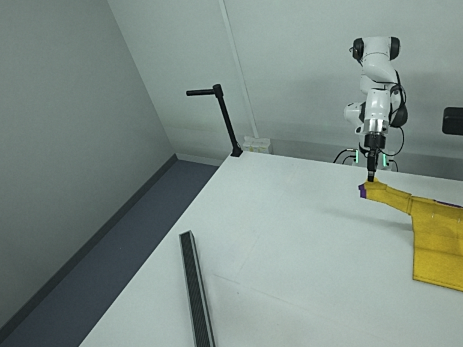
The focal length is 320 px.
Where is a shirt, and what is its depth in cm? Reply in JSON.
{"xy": [445, 244], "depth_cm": 118.1}
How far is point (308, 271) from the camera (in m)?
1.262
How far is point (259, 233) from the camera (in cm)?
146.9
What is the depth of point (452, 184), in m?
1.448
